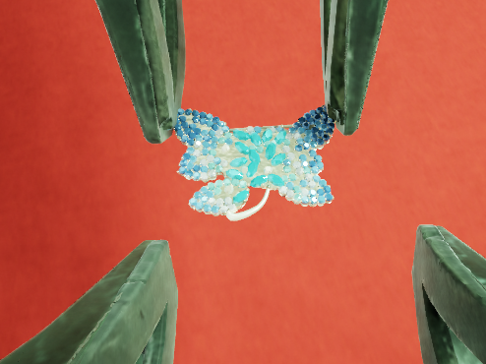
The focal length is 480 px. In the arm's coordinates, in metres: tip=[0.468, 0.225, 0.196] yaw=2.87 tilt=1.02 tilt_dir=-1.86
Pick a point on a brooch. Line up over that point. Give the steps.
Brooch: at (285, 170)
Where the gripper would land: (280, 335)
Offset right in the image ≈ 0.000 m
Offset up in the image ≈ 0.022 m
Image right, in the arm's axes = (cos(yaw), sin(yaw)) = (cos(2.87), sin(2.87)) = (-0.963, 0.268)
Image up, in the arm's axes = (-sin(yaw), cos(yaw)) = (-0.268, -0.963)
Move = offset right × image right + offset up × image up = 0.000 × (-0.963, 0.268) + 0.022 × (-0.268, -0.963) = (-0.006, -0.021) m
New position = tip + move = (0.468, 0.225) + (-0.006, -0.021) = (0.462, 0.204) m
Distance to move = √((-0.006)² + (-0.021)²) = 0.022 m
Lined up before moving (within 0.02 m)? 0.022 ≥ 0.02, so no
